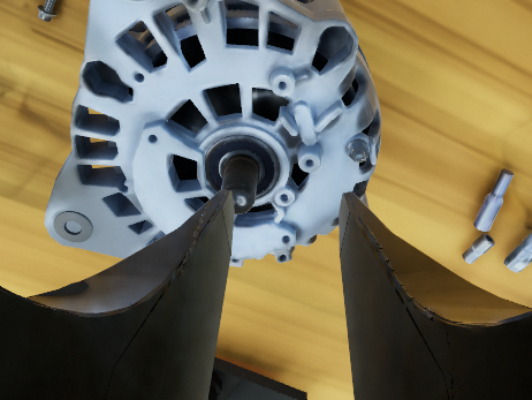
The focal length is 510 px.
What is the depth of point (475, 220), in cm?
38.3
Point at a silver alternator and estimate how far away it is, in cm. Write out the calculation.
Location: (198, 119)
Endpoints: (79, 78), (380, 136)
Apparent size = sqrt((380 - 79)^2 + (136 - 78)^2) = 307 px
True size: about 13.3 cm
Distance = focal length * true size / apparent size = 510 * 13.3 / 307 = 22.1 cm
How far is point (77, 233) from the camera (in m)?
0.25
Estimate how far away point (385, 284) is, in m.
0.09
